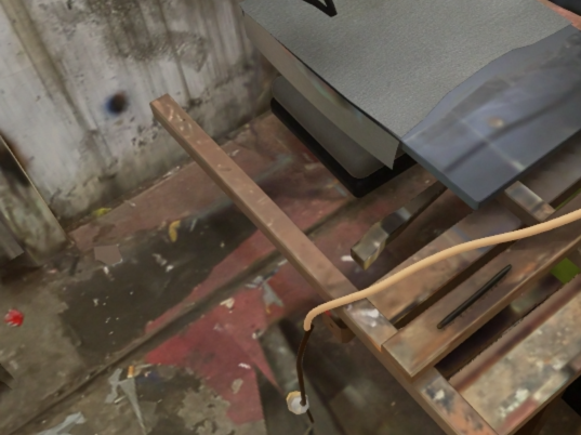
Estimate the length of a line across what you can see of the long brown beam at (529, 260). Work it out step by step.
Real span: about 5.8 cm
Edges: (514, 242), (542, 276)
Span in the image = sqrt((542 - 514)^2 + (276 - 242)^2) = 44 px
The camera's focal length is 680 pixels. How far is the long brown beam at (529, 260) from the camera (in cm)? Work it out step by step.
Depth = focal length * real span / span in the image = 680 * 5.8 / 44 = 89.6 cm
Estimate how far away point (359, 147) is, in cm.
198.0
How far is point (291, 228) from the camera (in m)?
0.978
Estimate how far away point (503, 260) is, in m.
0.904
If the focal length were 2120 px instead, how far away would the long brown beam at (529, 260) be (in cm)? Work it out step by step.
Depth = focal length * real span / span in the image = 2120 * 5.8 / 44 = 279.5 cm
